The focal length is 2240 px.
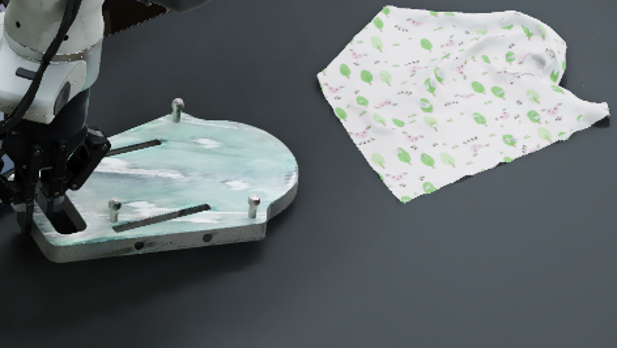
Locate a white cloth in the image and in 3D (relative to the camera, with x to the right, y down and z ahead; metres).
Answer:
[395,68], at (0.091, -0.110, 2.342)

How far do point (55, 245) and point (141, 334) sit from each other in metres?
0.114

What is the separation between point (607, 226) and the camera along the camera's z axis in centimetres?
216.1

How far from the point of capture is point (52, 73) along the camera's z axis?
6.378 ft

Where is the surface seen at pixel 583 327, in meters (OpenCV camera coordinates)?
(0.253, 0.141, 2.062)

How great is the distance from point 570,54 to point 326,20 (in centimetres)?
26.5

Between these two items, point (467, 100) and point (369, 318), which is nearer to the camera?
point (369, 318)

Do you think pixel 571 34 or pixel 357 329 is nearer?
pixel 357 329

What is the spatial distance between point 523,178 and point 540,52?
17.3cm

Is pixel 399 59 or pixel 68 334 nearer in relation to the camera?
pixel 68 334

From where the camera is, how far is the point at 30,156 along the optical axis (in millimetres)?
2038

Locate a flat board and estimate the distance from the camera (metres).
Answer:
(136, 199), 2.136 metres

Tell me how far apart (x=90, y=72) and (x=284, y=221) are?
0.964ft

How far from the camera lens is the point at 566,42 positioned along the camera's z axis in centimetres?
237.1

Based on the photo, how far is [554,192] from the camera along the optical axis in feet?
7.213

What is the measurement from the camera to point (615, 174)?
7.269 feet

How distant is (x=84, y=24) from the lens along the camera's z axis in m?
1.942

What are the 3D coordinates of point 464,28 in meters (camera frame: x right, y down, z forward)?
(0.166, -0.155, 2.386)

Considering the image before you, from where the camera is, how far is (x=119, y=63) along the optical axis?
236.6 cm
